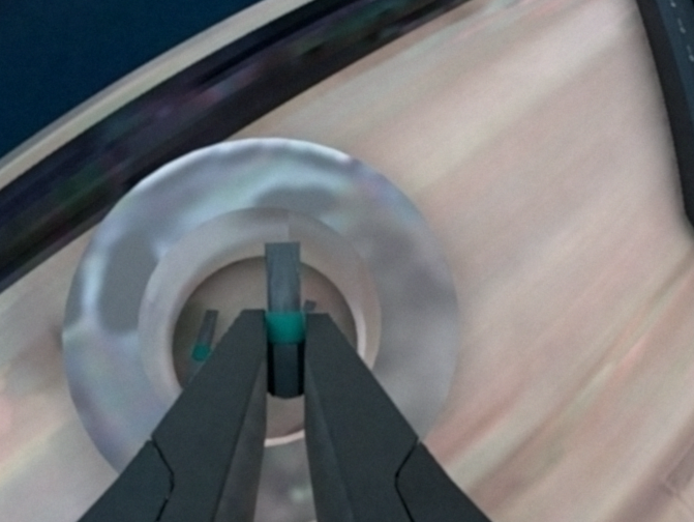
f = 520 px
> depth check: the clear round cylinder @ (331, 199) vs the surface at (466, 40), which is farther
The surface at (466, 40)
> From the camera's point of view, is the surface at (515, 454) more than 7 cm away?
Yes
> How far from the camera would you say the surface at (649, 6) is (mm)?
About 207 mm
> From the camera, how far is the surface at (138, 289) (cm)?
About 11.6 cm
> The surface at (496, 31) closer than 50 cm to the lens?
Yes
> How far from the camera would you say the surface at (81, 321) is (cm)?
About 11.1 cm
